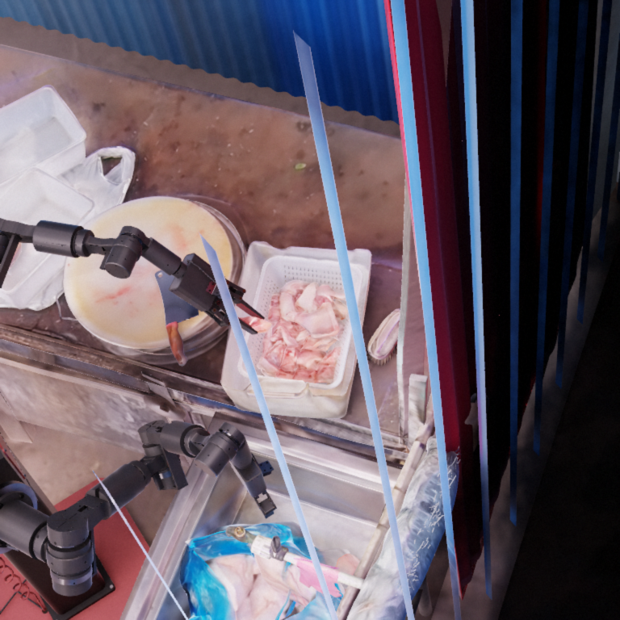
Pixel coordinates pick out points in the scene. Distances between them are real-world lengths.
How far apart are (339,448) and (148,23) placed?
6.437ft

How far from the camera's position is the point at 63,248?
3.260 metres

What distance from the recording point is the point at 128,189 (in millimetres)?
3882

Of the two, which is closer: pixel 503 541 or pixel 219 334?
pixel 219 334

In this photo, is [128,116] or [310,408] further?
[128,116]

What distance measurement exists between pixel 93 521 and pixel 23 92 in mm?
1429

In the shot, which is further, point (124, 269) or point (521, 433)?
point (521, 433)

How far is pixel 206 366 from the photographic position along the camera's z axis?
11.803ft

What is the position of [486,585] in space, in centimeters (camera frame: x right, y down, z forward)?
(47.5, 74.3, 402.8)

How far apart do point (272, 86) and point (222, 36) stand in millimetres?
251

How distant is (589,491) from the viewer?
4.206 metres

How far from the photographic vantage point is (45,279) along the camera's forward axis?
3745 mm

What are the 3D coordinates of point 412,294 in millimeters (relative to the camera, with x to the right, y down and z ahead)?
(195, -30, 2827)

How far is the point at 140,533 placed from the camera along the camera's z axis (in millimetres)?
4287

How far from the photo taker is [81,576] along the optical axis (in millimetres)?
3150

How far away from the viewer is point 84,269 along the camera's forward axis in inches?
143.48

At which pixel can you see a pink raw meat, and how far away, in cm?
(320,320), 353.8 cm

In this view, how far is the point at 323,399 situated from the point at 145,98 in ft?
3.593

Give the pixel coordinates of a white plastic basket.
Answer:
(272, 265)
